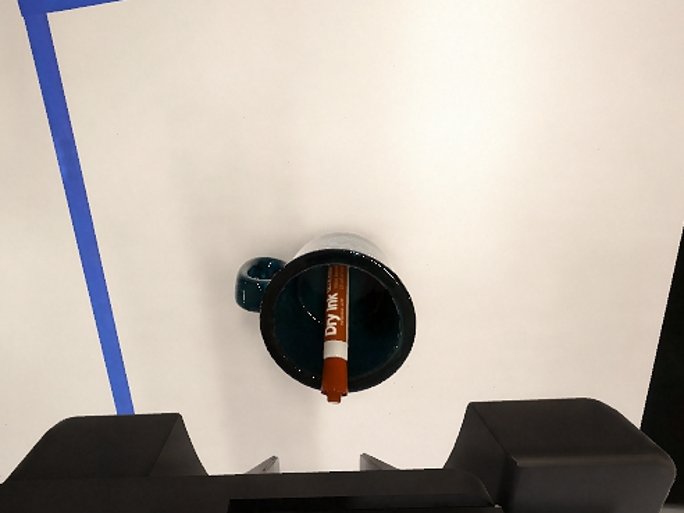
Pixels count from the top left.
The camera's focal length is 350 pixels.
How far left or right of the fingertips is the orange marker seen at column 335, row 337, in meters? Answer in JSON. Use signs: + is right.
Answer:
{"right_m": 0.017}
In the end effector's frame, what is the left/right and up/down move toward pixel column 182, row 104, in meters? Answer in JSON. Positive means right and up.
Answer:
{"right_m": -0.110, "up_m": 0.154}
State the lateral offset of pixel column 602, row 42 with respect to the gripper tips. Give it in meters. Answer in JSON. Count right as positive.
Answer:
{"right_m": 0.199}
